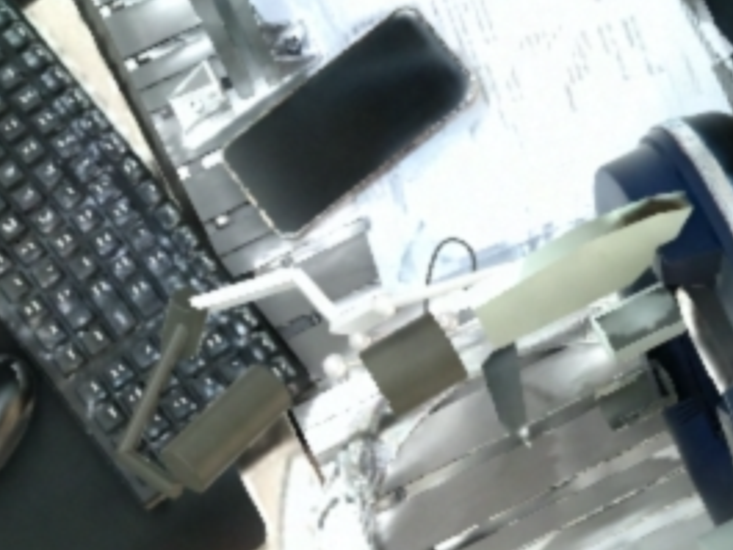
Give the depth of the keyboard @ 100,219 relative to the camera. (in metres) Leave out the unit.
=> 1.29
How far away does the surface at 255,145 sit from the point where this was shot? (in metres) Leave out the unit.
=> 1.29
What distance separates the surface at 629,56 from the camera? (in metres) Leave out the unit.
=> 1.28
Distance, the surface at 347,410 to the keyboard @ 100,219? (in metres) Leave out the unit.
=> 0.19
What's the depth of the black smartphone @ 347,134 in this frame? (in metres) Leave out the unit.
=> 1.28
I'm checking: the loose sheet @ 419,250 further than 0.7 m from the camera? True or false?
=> true
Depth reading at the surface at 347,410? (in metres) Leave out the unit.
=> 1.25
